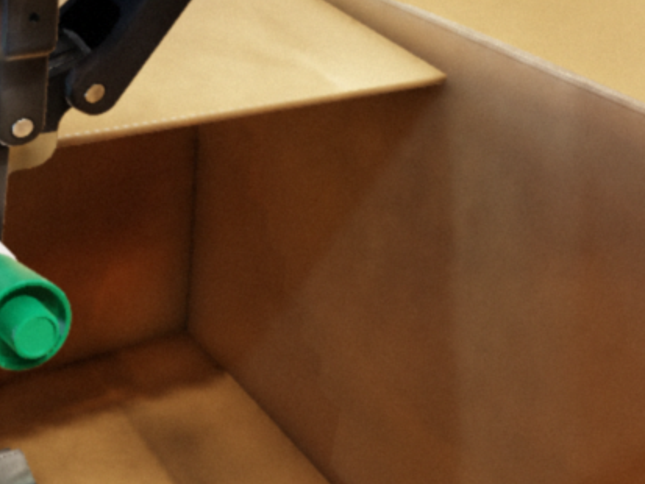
Q1. Which has more distance from the camera: the surface at (192, 277) or the surface at (439, 397)?
A1. Comparing how far the surface at (439, 397) and the surface at (192, 277) are from the camera, the farther is the surface at (192, 277).

Q2. Find the real distance, not the image one, between the surface at (102, 275) and the surface at (439, 397).
A2. The surface at (102, 275) and the surface at (439, 397) sit about 8.7 inches from each other.

Q3. Figure out whether the surface at (598, 394) or the surface at (102, 275) is nearer the camera.
A3. Comparing how far the surface at (102, 275) and the surface at (598, 394) are from the camera, the nearer is the surface at (598, 394).

